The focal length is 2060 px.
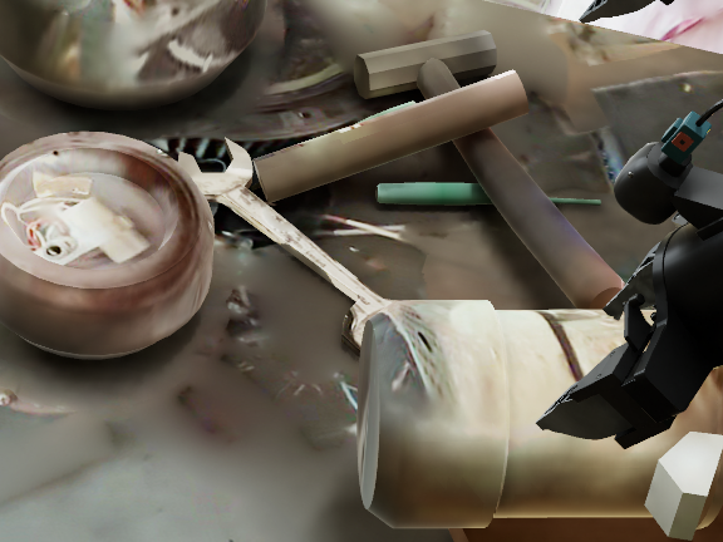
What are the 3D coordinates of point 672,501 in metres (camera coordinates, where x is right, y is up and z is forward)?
(0.166, -0.123, 1.099)

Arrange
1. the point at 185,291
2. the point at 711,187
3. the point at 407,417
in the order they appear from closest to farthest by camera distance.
the point at 711,187
the point at 407,417
the point at 185,291

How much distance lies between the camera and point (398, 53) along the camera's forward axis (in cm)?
153.6

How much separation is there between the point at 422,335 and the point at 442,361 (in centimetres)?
2.1

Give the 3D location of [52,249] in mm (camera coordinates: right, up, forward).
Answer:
(-198, 14, 1320)

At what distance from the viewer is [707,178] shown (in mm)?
892

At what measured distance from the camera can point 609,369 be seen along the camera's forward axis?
2.946 feet

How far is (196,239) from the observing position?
1.320 m

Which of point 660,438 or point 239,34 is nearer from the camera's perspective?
point 660,438

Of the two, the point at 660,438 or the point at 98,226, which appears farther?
the point at 98,226

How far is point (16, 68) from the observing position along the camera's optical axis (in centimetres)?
149.2

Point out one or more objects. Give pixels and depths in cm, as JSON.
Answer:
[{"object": "green screwdriver", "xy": [443, 190], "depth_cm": 146.4}, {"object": "brown pipe", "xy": [384, 132], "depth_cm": 144.4}, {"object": "round brownish housing", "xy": [75, 262], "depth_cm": 131.4}, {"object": "hammer", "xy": [566, 262], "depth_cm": 136.9}, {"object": "spanner", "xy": [239, 172], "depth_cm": 146.5}]

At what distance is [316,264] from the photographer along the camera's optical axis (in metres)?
1.409

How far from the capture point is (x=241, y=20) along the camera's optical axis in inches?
58.45

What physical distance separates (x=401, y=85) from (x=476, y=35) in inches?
2.92

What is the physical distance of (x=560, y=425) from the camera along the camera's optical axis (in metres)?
0.957

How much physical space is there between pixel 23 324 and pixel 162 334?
89 mm

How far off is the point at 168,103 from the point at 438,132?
21.0 centimetres
